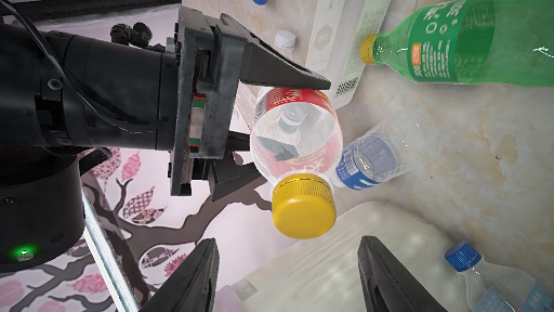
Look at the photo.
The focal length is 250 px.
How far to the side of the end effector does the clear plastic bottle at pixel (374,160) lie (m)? right: 0.100 m
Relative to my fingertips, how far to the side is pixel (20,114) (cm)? left: 11.6 cm
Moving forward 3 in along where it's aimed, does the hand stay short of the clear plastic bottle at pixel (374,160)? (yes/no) yes
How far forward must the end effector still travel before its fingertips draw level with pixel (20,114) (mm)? 36 mm
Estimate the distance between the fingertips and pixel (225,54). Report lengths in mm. 90 mm
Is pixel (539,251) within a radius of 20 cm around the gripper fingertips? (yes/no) no
